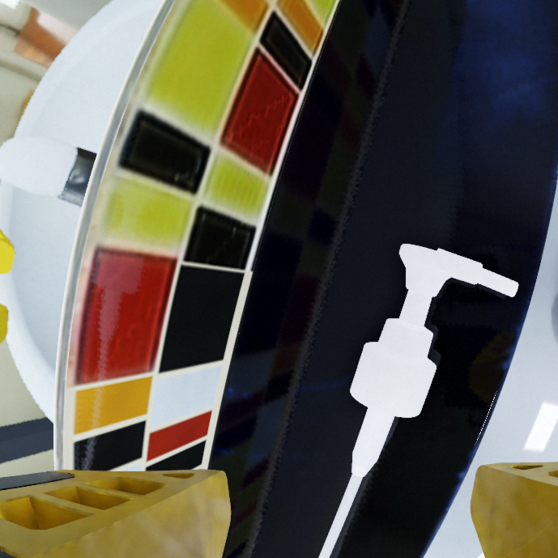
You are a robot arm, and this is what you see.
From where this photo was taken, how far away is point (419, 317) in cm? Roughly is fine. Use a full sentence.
In camera coordinates, point (419, 317) has a depth of 13 cm.
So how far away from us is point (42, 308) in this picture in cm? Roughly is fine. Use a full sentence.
Point (42, 308) lies at roughly 9 cm from the camera.
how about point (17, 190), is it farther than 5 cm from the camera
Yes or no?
yes
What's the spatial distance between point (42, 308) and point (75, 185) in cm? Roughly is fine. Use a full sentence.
The distance separating point (42, 308) and point (75, 185) is roughly 3 cm.
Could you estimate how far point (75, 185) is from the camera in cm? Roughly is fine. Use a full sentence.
Point (75, 185) appears at a camera distance of 9 cm.
